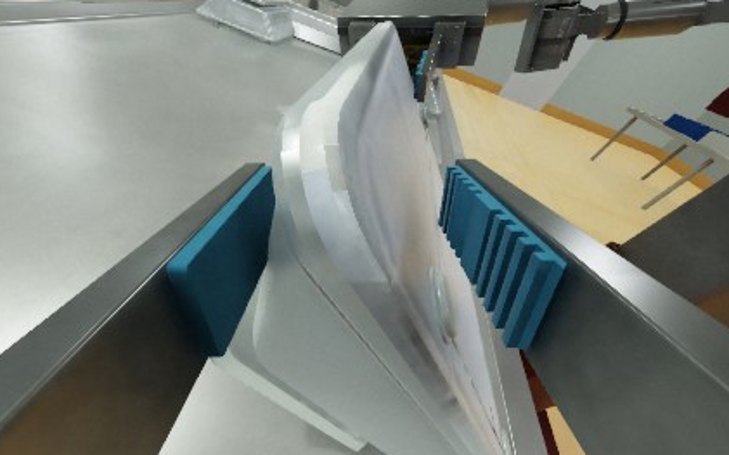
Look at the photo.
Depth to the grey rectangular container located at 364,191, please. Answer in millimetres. From the look of it, the grey rectangular container located at 364,191 is 50 millimetres from the camera.
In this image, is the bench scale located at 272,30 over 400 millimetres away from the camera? yes
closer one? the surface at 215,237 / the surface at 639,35 Measured from the camera, the closer of the surface at 215,237 and the surface at 639,35 is the surface at 215,237.
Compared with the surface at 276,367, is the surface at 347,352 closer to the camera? yes
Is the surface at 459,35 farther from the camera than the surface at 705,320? yes
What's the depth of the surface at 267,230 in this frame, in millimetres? The z-distance from the camera to the surface at 267,230 is 71 millimetres.
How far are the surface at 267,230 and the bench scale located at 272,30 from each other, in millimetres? The straight-line distance between the surface at 267,230 and the bench scale located at 272,30 is 1151 millimetres.
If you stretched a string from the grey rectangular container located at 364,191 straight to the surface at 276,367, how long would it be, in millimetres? The distance separating the grey rectangular container located at 364,191 and the surface at 276,367 is roughly 103 millimetres.
